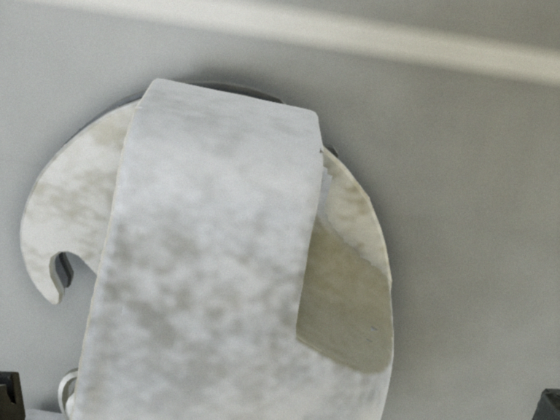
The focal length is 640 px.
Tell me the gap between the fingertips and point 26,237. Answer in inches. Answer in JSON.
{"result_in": 2.0}
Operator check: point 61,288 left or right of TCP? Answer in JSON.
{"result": "left"}
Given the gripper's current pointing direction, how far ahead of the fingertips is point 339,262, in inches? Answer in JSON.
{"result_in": 0.6}
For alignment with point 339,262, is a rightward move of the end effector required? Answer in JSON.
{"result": true}
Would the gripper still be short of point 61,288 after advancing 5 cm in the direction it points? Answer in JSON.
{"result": false}
